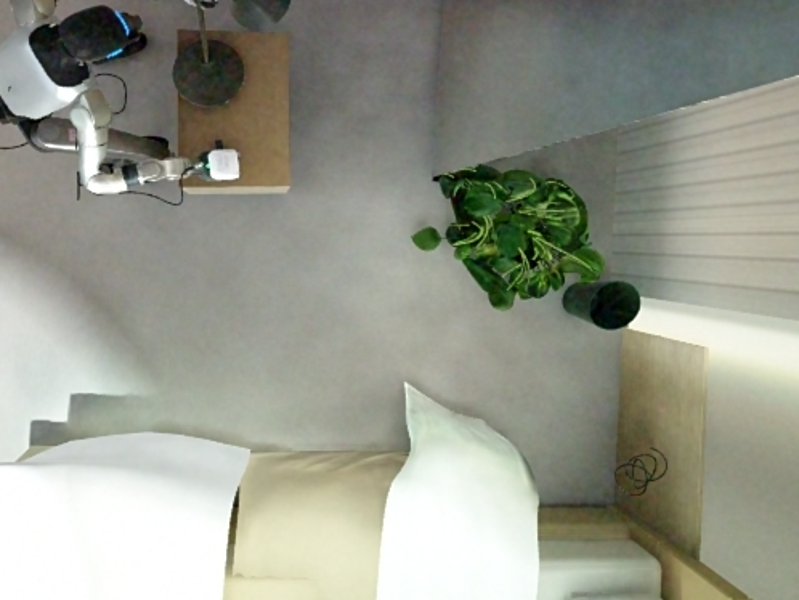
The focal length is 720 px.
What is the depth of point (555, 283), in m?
2.435
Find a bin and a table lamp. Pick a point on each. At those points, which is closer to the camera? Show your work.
Bin: pixel (607, 295), depth ≈ 278.6 cm
Table lamp: pixel (198, 69), depth ≈ 210.3 cm
Compare the depths: 210.3 < 278.6
Closer to the camera: table lamp
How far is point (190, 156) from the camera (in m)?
2.111
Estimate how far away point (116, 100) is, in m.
2.519
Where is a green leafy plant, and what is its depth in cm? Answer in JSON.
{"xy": [515, 241], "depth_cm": 241.2}
